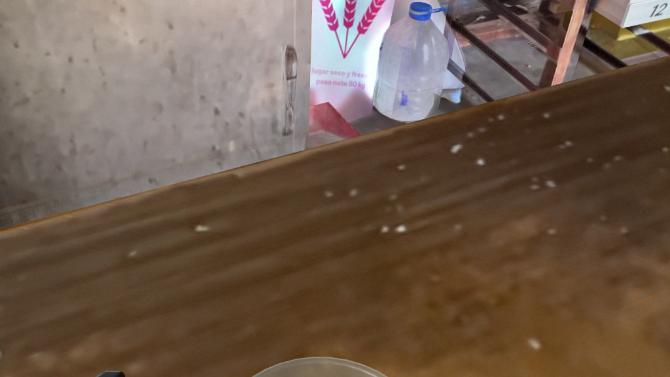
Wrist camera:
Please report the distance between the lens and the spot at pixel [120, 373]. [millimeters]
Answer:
106 mm or so.
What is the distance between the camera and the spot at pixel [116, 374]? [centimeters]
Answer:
10.5 cm, roughly.
